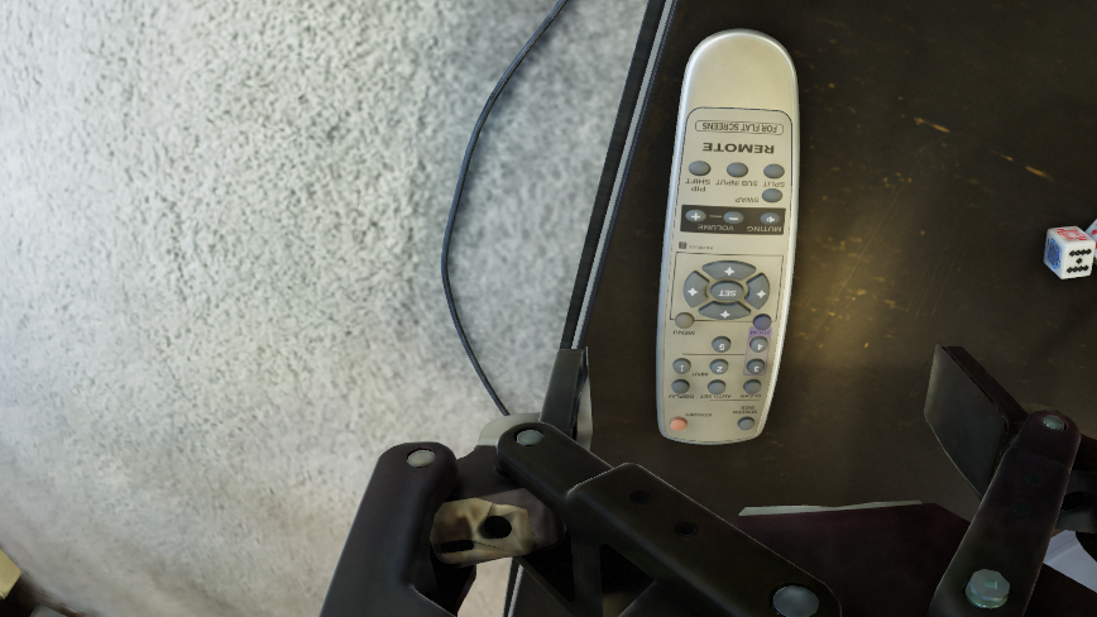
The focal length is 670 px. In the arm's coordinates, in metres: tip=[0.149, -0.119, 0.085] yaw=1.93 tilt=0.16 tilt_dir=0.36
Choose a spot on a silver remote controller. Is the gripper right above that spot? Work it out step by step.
Silver remote controller: pixel (712, 201)
Going straight down, the gripper lands at: (729, 254)
Error right in the picture ≈ -0.007 m
Error up in the picture ≈ 0.019 m
Picture right, in the arm's axes = (cos(yaw), sin(yaw)) = (cos(1.93), sin(1.93)) = (-0.352, 0.936)
Picture up, in the arm's axes = (-sin(yaw), cos(yaw)) = (-0.936, -0.352)
Move = error right × picture right + error up × picture up = -0.007 × (-0.352, 0.936) + 0.019 × (-0.936, -0.352) = (-0.015, -0.013) m
Target = tip + move = (0.149, -0.119) + (-0.015, -0.013) = (0.134, -0.132) m
Distance to move = √((-0.015)² + (-0.013)²) = 0.01985 m
Lined up (within 0.02 m)? 0.01985 < 0.02, so yes
